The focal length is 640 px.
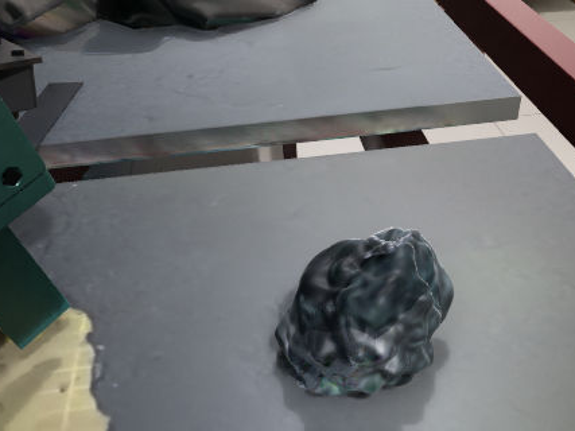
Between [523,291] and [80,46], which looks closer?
[523,291]

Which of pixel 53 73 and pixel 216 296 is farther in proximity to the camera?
pixel 53 73

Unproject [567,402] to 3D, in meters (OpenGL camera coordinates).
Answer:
(0.101, -0.067, -0.229)

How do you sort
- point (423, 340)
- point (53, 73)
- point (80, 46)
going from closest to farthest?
point (423, 340) → point (53, 73) → point (80, 46)

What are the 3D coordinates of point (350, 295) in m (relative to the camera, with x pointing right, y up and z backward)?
(0.022, -0.028, -0.225)

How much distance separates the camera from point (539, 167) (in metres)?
0.35

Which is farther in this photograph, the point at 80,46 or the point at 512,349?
the point at 80,46

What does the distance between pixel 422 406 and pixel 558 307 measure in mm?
79

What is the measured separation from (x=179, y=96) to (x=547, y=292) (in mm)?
281

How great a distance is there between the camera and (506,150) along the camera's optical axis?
1.203ft

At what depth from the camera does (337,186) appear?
13.66 inches

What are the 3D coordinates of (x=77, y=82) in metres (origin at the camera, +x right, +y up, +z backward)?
(-0.154, 0.097, -0.470)

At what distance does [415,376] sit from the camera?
0.794 ft

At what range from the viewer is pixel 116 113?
1.415ft

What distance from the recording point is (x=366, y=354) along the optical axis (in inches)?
8.54

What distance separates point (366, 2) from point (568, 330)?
408 mm

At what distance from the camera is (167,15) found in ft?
1.79

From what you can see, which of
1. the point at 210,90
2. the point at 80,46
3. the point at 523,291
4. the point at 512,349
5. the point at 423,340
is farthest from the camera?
the point at 80,46

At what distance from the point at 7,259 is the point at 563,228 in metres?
0.25

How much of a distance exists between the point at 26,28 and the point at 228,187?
0.29 m

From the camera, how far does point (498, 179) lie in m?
0.34

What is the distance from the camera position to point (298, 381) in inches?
9.55

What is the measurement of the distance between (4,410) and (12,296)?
0.04 metres
